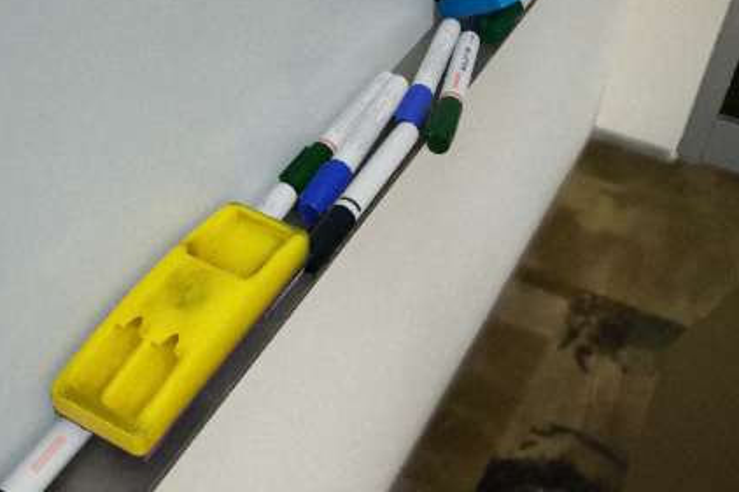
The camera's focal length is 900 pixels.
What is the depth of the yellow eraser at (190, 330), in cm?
43.1
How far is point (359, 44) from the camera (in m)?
0.581
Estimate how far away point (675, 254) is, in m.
1.687
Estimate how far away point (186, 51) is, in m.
0.403
